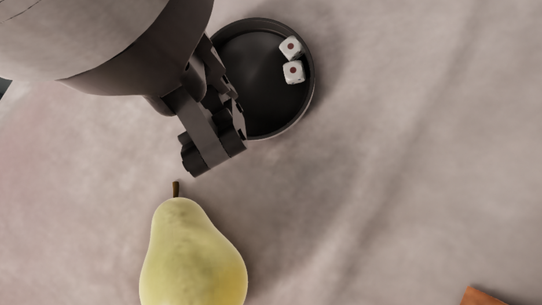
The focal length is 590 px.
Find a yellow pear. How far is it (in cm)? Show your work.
Pixel: (173, 273)
Edge pixels: (141, 303), (222, 234)
Size in the image = sqrt((222 - 141)**2 + (303 - 234)**2) = 106 px
True size ~ 6.4 cm
Depth = focal length * true size / size in the image = 590 * 6.4 / 106 = 35.6 cm
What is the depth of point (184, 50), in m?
0.198
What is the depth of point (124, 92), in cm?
20.5
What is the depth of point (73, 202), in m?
0.431
